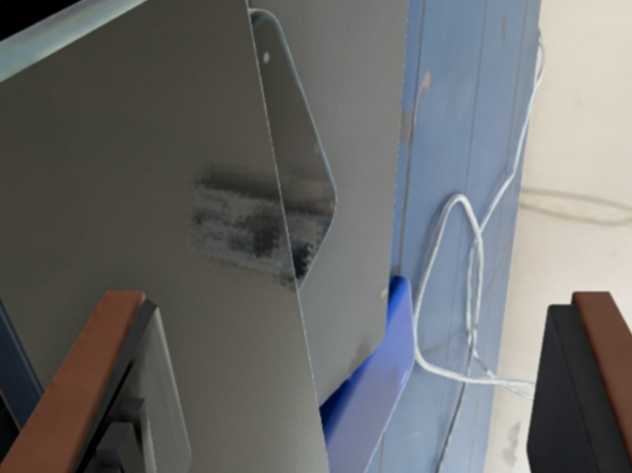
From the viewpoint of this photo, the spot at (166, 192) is 13.8 cm away.
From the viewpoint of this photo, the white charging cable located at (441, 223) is 48.1 cm away.
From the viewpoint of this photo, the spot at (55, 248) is 11.6 cm away.
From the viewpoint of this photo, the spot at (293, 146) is 20.1 cm away.
